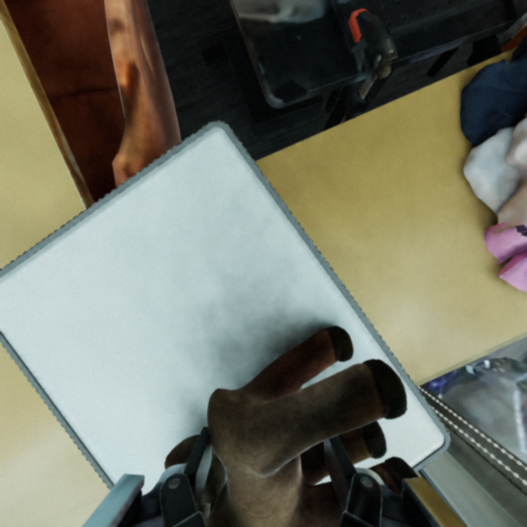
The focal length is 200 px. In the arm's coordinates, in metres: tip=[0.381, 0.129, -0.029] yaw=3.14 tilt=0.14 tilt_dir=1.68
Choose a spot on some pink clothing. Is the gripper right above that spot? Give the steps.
Pink clothing: pixel (517, 265)
Going straight down, the gripper lands at: (267, 417)
Offset right in the image ≈ 0.399 m
Offset up in the image ≈ 0.116 m
Image right, in the arm's axes = (cos(yaw), sin(yaw)) = (cos(3.14), sin(3.14)) = (-1.000, 0.002)
Image up, in the arm's axes = (-sin(yaw), cos(yaw)) = (-0.002, -1.000)
Move = offset right × image right + offset up × image up = 0.399 × (-1.000, 0.002) + 0.116 × (-0.002, -1.000) = (-0.399, -0.115) m
Goal = tip + move = (0.381, 0.129) + (-0.399, -0.115) = (-0.018, 0.014) m
Length of the move = √((-0.399)² + (-0.115)²) = 0.415 m
Lined up (within 0.02 m)? 0.415 ≥ 0.02, so no
